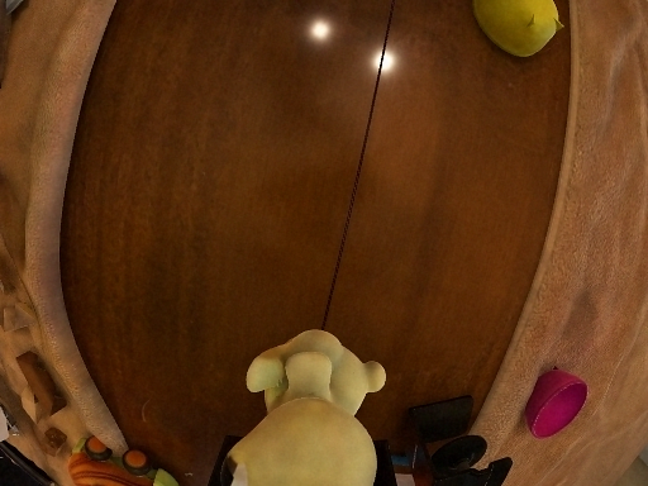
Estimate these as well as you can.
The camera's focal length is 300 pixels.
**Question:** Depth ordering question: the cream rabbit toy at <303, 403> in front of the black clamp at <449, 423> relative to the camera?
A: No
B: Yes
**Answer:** B

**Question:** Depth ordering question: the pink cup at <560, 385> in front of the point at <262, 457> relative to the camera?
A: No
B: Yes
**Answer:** A

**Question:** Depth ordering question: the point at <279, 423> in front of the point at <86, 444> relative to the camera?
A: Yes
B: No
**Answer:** A

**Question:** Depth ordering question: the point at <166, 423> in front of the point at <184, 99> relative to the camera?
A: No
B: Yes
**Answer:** A

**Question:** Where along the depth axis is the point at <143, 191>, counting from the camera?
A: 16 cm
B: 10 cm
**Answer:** A

